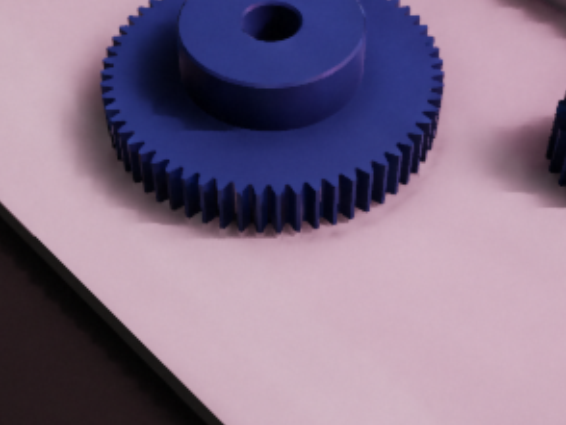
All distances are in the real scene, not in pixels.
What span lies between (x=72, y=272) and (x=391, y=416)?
0.058m

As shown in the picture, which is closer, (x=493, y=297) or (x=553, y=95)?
(x=493, y=297)

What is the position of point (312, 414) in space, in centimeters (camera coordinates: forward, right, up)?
(15.7, 0.4, -3.0)

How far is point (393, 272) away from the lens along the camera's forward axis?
0.174 meters

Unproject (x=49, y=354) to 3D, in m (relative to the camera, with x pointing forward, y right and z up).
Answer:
(0.172, -0.038, -0.023)

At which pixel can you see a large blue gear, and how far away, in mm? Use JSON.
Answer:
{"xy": [247, 87], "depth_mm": 174}

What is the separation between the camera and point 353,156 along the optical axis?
0.582ft

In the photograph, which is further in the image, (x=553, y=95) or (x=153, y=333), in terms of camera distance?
(x=553, y=95)

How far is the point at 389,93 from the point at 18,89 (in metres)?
0.072

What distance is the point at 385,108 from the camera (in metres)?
0.185

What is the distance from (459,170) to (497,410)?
0.048 metres

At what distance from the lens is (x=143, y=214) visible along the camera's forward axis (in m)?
0.183

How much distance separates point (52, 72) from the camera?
0.678 feet

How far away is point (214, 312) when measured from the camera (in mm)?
169

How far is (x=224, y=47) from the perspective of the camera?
7.07 inches

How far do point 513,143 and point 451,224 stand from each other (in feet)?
0.076

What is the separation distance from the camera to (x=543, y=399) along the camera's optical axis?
15.9 cm
